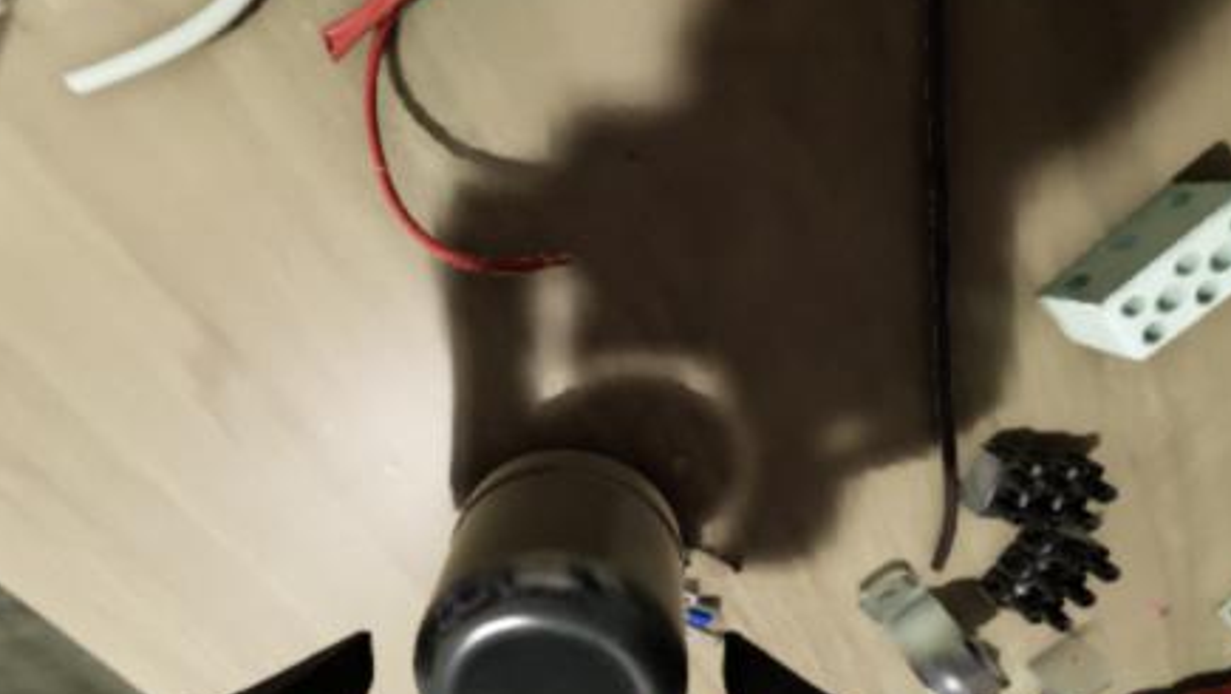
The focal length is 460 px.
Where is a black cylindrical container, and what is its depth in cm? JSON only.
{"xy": [524, 587], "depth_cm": 9.7}
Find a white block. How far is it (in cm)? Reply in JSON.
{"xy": [1110, 279], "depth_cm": 11.2}
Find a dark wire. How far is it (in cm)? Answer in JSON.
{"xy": [938, 162], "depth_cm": 11.1}
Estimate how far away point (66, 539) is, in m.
0.152
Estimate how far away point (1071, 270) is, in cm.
12.1
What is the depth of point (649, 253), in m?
0.123
